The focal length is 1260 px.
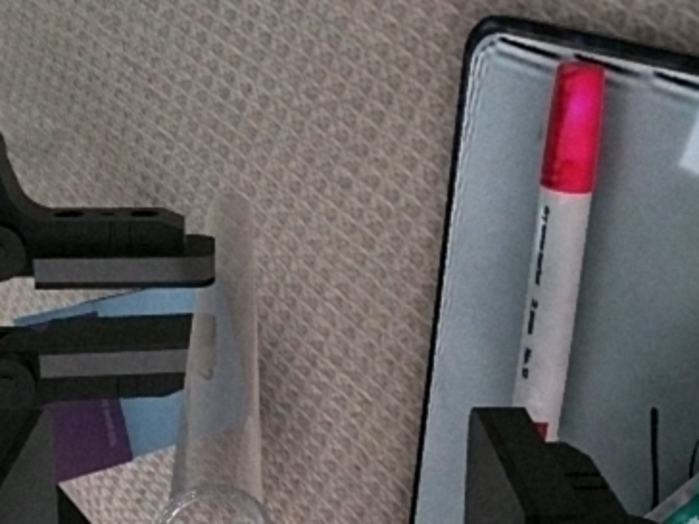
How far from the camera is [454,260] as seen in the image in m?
0.451

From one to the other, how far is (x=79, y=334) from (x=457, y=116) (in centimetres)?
20.4

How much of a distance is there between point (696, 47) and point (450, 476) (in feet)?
0.596

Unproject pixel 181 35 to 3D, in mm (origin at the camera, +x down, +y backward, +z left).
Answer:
(-99, -553, 74)

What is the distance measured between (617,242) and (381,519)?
173 millimetres

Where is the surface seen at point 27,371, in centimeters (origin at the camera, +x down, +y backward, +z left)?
(2.3, -26.1, 6.8)

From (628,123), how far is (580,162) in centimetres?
1.8

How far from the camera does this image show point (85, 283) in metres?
0.259

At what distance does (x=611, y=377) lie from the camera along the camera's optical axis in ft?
1.344

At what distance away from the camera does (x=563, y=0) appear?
16.05 inches

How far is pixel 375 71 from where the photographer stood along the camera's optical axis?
0.472 metres

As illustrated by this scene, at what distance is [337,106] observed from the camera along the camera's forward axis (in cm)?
49.0

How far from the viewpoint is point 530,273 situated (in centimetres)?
40.9

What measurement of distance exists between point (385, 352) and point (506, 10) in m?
0.142

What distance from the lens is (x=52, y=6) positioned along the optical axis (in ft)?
2.049

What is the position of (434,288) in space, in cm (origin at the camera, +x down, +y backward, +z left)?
(1.0, -46.8, -3.2)

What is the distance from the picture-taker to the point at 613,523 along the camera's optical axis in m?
0.124
